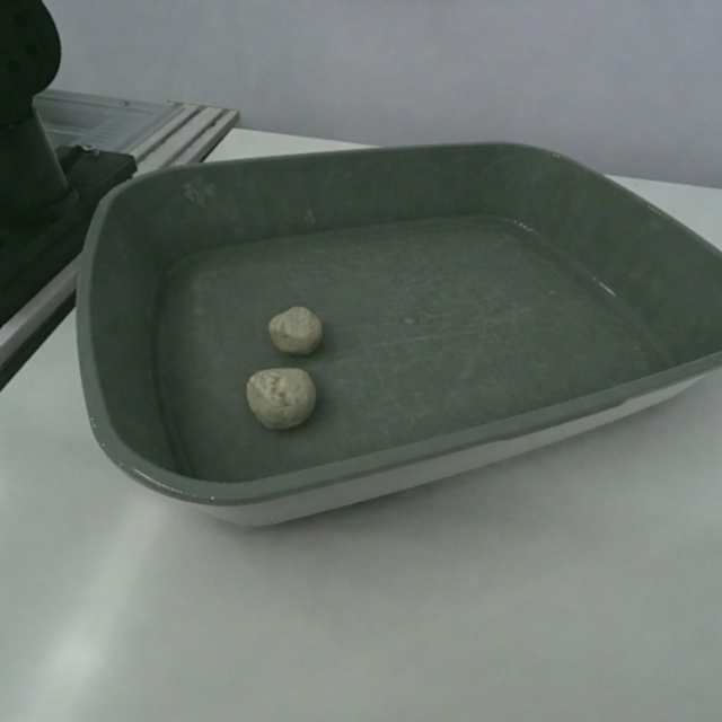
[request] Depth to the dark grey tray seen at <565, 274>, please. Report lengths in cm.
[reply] 35.6
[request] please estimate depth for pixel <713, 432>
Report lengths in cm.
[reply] 26.2
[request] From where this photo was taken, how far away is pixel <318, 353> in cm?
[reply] 27.7
